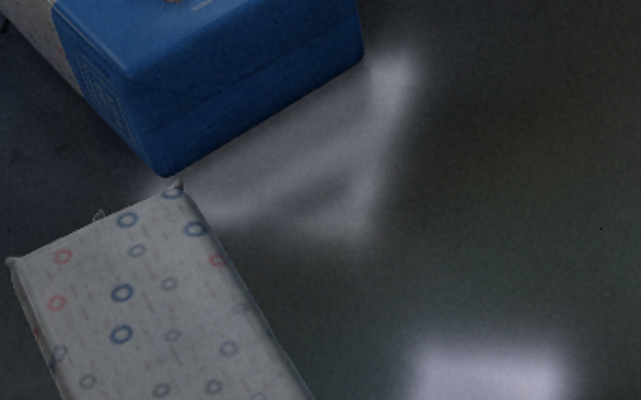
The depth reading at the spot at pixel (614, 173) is 784 mm.
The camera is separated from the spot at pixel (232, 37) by 810 mm.
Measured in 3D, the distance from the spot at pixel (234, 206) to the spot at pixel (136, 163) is 78 mm.
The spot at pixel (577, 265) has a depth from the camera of 743 mm.
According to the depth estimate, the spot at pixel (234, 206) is 819 mm from the camera.
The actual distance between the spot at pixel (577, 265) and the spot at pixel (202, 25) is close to 251 mm.
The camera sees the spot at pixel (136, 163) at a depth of 860 mm.
